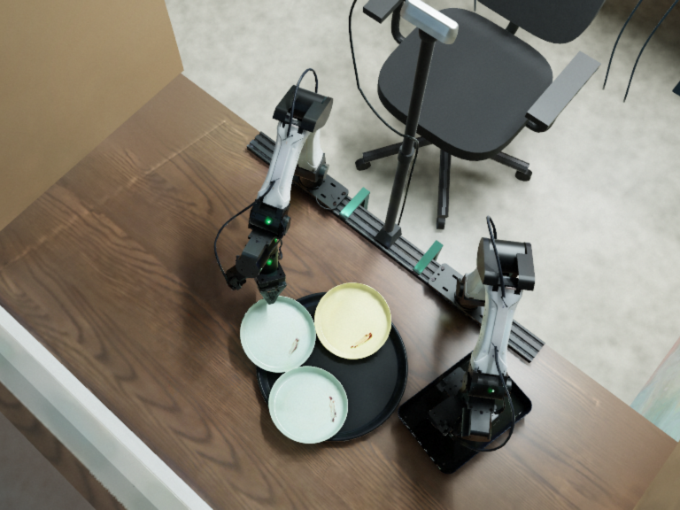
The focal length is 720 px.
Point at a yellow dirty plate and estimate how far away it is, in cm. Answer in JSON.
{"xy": [350, 306], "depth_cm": 177.8}
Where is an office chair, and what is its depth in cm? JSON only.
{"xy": [519, 86], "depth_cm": 228.6}
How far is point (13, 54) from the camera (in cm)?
155.2
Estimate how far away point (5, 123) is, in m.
1.674
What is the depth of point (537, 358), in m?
1.726
